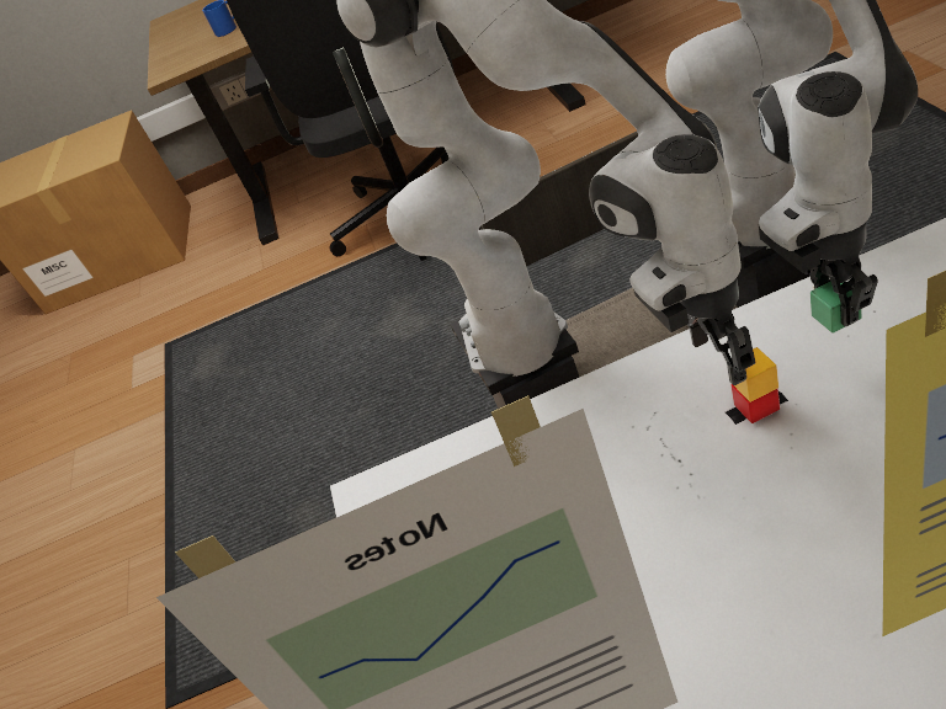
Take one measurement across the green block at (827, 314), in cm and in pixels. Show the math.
Actual span: about 6.7 cm
Opposite edges: (820, 285), (832, 333)
Span in pixels = sqrt((832 - 820)^2 + (333 - 285)^2) = 49 px
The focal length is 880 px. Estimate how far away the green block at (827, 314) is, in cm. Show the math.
Depth = focal length * actual span / span in pixels = 880 * 6.7 / 49 = 120.3 cm
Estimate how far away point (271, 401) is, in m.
2.686
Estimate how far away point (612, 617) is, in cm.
50.3
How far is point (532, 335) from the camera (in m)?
1.472
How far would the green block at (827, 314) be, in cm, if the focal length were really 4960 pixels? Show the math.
Depth = focal length * actual span / span in pixels = 4960 * 6.7 / 49 = 678.2 cm
